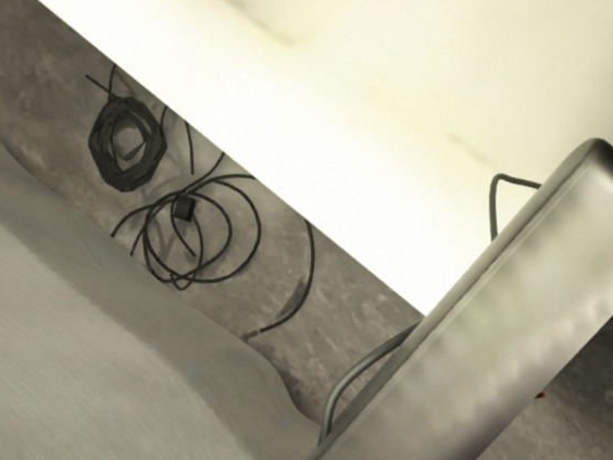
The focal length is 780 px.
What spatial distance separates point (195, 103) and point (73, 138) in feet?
3.288

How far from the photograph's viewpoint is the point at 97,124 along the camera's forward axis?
1790 millimetres

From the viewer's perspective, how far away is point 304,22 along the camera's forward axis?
2.961ft

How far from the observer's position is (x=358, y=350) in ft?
5.140

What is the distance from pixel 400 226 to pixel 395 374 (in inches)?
23.65

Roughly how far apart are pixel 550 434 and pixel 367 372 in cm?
36.1

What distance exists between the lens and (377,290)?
5.170 ft

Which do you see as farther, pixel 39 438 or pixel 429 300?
pixel 429 300

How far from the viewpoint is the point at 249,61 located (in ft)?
2.998

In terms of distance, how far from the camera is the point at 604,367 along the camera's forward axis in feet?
4.718

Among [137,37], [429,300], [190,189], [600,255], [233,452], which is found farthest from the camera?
[190,189]

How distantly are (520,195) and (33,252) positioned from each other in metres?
0.805

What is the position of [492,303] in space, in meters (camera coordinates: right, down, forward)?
(0.055, 0.022, 0.230)

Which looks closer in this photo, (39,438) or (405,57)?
(39,438)

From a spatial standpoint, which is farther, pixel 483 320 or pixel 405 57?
pixel 405 57

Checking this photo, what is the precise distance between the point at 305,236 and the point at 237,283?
17.9 centimetres

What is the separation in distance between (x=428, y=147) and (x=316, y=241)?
0.805 meters

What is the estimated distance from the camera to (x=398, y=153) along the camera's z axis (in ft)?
2.777

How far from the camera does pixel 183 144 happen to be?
1.751 m

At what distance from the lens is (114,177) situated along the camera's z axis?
5.760 feet

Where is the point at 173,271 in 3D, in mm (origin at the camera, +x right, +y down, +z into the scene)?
(-291, 90, 1693)

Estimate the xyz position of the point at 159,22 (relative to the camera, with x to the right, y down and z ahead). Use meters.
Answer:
(-0.182, -0.256, 0.956)

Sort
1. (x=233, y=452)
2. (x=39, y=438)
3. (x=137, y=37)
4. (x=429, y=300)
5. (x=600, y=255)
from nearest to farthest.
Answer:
(x=600, y=255), (x=39, y=438), (x=429, y=300), (x=137, y=37), (x=233, y=452)
